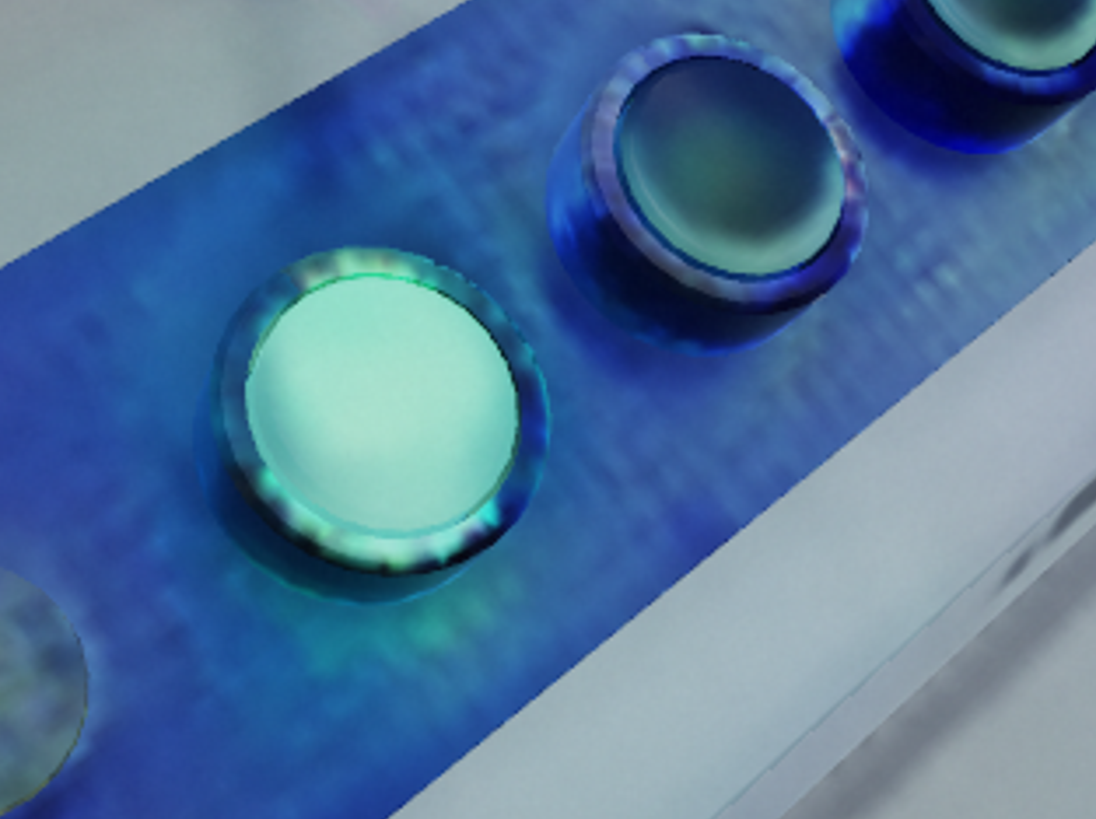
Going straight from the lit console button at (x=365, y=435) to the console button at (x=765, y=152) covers two inches.
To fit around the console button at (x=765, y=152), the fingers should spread one inch.
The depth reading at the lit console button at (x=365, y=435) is six inches.
